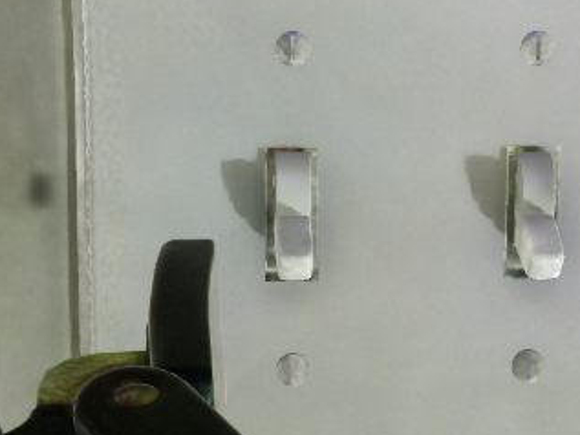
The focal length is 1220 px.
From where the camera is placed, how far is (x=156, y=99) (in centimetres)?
22.8

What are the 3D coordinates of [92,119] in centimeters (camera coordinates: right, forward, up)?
(-3.6, 22.6, 1.8)

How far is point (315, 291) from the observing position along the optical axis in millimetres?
233

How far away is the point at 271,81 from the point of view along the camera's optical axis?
0.23 m

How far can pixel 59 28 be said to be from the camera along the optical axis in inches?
9.05

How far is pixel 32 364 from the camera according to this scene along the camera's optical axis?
0.768ft

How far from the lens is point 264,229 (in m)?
0.23

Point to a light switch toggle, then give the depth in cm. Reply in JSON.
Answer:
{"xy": [537, 214], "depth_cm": 23.1}

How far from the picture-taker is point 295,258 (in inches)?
8.69

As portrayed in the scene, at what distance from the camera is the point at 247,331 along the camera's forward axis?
0.764 feet

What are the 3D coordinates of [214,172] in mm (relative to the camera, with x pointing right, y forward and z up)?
(-14, 230, 8)
